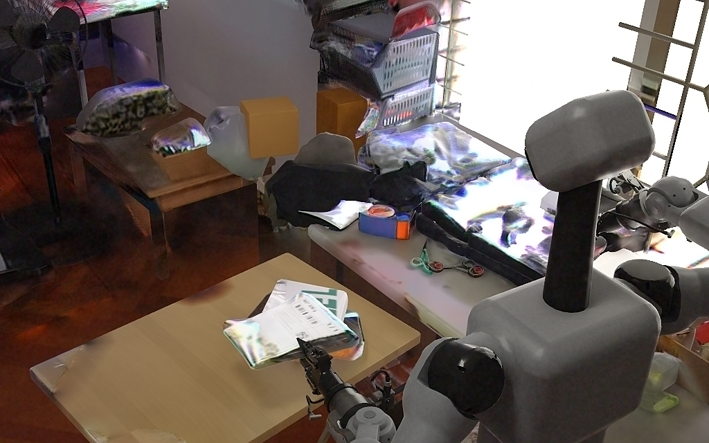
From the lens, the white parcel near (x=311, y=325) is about 174 cm away.
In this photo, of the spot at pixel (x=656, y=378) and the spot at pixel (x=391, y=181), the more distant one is the spot at pixel (x=391, y=181).
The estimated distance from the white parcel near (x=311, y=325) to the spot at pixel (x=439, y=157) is 94 cm.
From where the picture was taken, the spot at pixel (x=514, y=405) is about 124 cm away.
